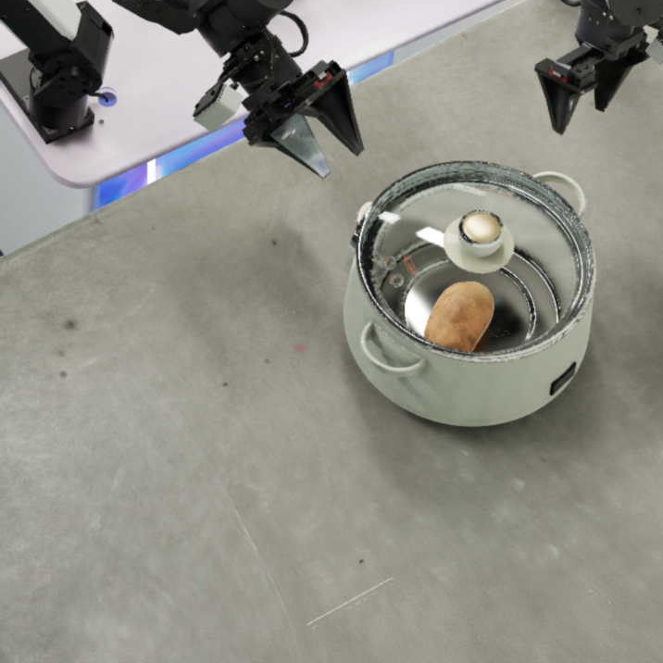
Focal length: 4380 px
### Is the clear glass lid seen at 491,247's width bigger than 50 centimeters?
nope

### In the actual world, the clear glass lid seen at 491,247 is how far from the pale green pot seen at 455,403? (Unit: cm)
about 16 centimeters

